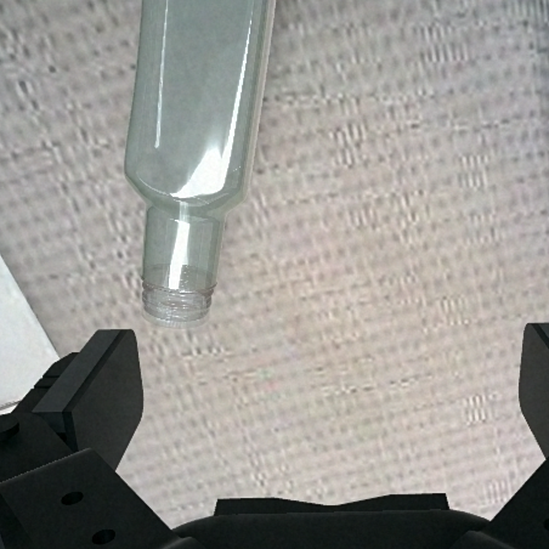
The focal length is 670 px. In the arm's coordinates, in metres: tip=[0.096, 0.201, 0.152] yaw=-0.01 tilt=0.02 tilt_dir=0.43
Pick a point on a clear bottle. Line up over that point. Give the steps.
Clear bottle: at (213, 103)
Where the gripper would land: (324, 173)
Gap right in the picture ≈ -0.049 m
Gap up in the picture ≈ 0.043 m
Picture right, in the arm's axes = (cos(yaw), sin(yaw)) = (cos(-0.01), sin(-0.01)) = (1.000, -0.010)
Picture up, in the arm's axes = (-sin(yaw), cos(yaw)) = (0.010, 1.000)
Move = gap right · picture right + gap up · picture up = -0.049 · (1.000, -0.010) + 0.043 · (0.010, 1.000) = (-0.049, 0.043) m
New position = tip + move = (0.096, 0.201) + (-0.049, 0.043) = (0.047, 0.244) m
Distance to move = √((-0.049)² + 0.043²) = 0.065 m
Lined up already (within 0.02 m)? 0.065 ≥ 0.02, so no
